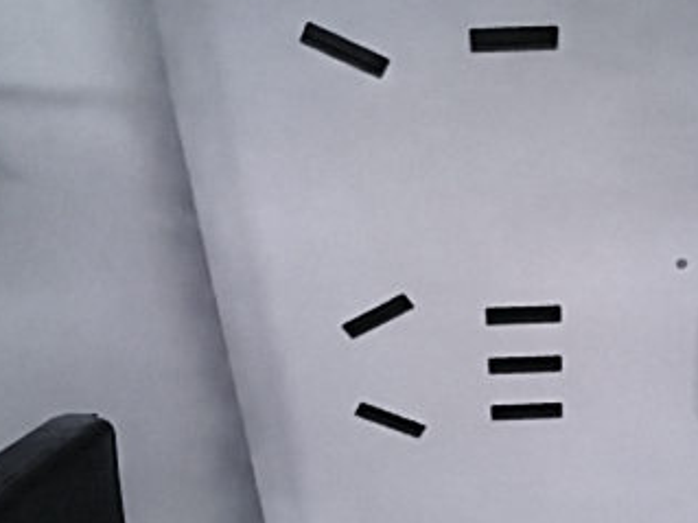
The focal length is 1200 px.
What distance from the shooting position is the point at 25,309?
15.7 centimetres

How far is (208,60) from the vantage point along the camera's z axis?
10.5cm

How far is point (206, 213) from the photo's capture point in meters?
0.116

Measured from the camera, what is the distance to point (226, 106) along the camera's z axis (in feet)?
0.350

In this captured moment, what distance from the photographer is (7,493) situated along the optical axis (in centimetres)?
10.8

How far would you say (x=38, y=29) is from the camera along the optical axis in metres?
0.134

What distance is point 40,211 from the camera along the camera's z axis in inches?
5.83

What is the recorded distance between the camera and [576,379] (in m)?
0.120
